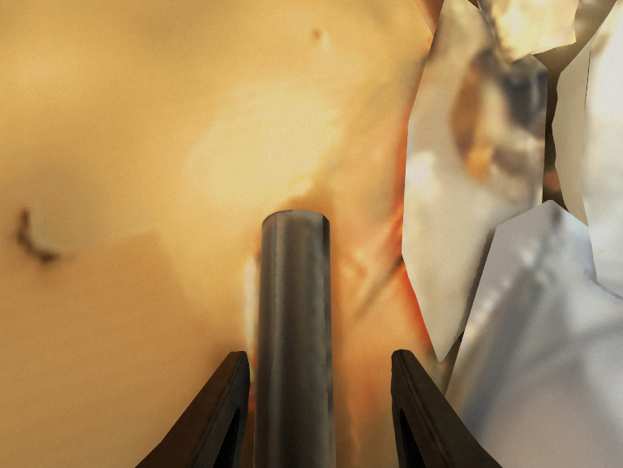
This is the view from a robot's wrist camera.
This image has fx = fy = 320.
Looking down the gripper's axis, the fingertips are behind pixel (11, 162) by 57 mm.
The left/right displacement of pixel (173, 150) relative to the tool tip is 63 mm to the left.
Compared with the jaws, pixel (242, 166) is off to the left.
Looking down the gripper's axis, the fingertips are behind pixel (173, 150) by 71 mm.
